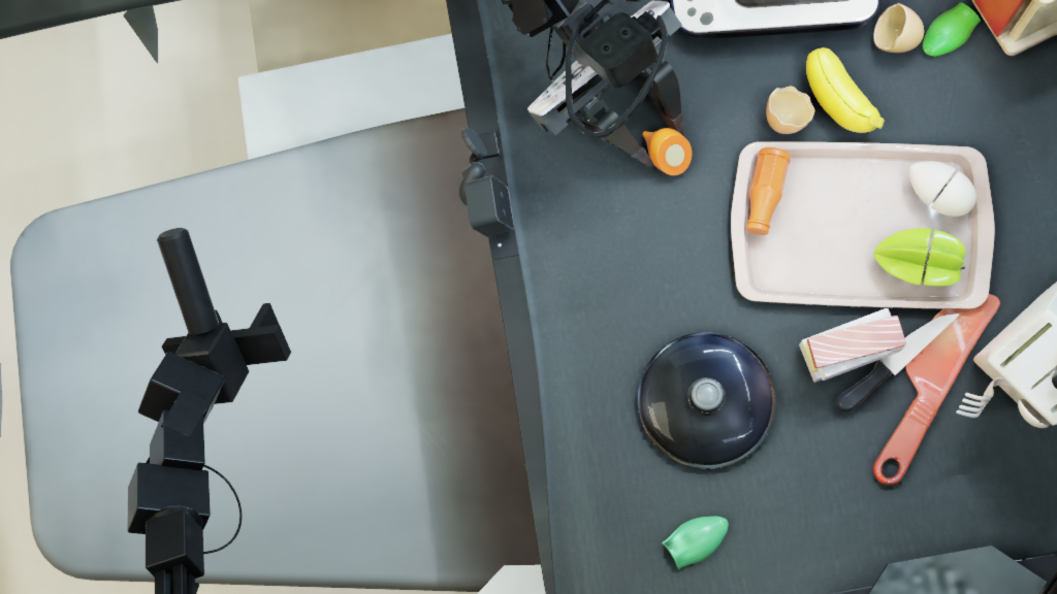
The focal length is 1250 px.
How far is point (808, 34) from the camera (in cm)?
116.2
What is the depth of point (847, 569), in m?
1.060
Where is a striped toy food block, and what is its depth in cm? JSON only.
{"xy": [847, 339], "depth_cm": 103.4}
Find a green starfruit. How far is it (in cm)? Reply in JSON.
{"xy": [938, 274], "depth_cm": 106.7}
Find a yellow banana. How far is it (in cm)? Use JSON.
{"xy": [850, 112], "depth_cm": 110.7}
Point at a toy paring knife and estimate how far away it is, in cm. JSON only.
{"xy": [879, 368], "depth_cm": 107.8}
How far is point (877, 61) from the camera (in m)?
1.150
